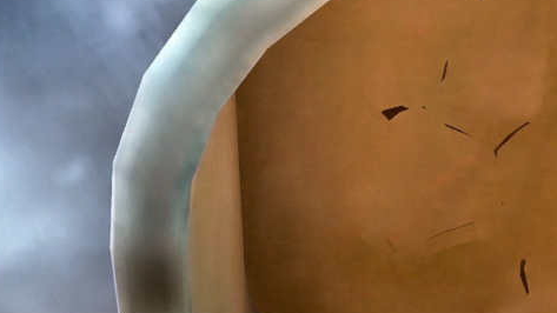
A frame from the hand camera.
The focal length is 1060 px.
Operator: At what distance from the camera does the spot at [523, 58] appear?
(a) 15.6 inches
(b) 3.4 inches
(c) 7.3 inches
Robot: c
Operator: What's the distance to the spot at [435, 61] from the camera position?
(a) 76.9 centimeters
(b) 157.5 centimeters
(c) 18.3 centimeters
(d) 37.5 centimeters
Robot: c
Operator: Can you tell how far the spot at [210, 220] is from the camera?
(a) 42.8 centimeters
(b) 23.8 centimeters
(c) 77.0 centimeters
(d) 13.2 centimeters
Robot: d
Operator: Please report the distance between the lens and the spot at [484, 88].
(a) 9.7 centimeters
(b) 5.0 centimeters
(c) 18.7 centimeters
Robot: c
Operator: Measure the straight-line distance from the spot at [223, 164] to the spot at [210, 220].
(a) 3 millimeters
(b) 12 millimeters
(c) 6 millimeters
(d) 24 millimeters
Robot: d
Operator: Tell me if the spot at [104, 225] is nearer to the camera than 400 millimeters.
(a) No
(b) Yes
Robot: b
